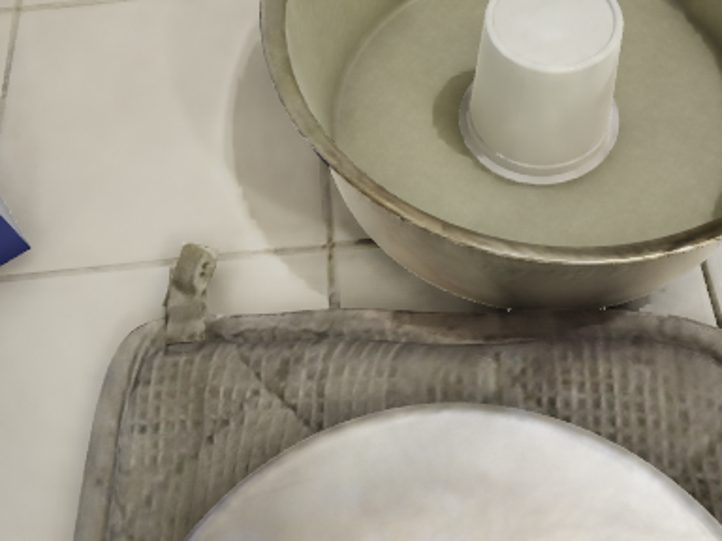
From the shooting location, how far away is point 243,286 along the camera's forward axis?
0.260 m

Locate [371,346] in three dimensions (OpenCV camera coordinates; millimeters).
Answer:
(3, 21, 238)

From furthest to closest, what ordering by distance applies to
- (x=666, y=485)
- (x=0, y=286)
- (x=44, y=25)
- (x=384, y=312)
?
1. (x=44, y=25)
2. (x=0, y=286)
3. (x=384, y=312)
4. (x=666, y=485)

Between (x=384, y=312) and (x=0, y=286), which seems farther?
(x=0, y=286)

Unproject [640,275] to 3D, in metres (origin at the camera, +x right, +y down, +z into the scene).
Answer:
(0.072, 0.001, 0.216)

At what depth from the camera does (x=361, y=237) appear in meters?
0.265

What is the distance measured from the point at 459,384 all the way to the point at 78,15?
20.1 cm

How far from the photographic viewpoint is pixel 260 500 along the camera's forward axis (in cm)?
20.0

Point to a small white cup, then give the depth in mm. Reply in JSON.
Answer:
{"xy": [553, 108], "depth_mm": 236}

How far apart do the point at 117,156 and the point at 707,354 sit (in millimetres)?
195

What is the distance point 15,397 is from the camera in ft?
0.824

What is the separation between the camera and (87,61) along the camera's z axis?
0.307m

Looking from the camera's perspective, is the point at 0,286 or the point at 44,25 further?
the point at 44,25

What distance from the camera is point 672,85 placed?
0.907ft

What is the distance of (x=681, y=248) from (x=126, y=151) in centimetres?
18.3

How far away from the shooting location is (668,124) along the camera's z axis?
270mm

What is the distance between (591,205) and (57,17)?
0.205 m

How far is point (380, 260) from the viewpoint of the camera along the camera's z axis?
260 mm
